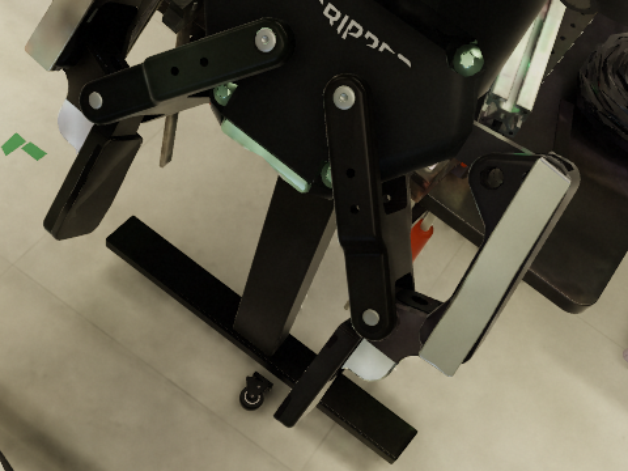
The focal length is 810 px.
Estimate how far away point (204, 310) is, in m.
1.342
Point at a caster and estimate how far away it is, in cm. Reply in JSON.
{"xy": [253, 398], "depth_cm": 136.4}
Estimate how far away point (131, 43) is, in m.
0.250
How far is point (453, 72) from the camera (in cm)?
19.6
